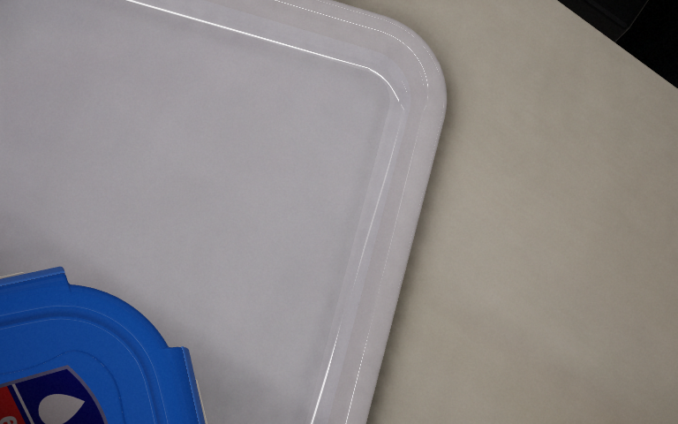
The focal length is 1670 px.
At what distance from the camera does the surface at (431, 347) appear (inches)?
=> approximately 24.4 inches
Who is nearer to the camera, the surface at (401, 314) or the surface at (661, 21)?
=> the surface at (401, 314)
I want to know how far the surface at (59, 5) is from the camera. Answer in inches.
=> approximately 24.4 inches
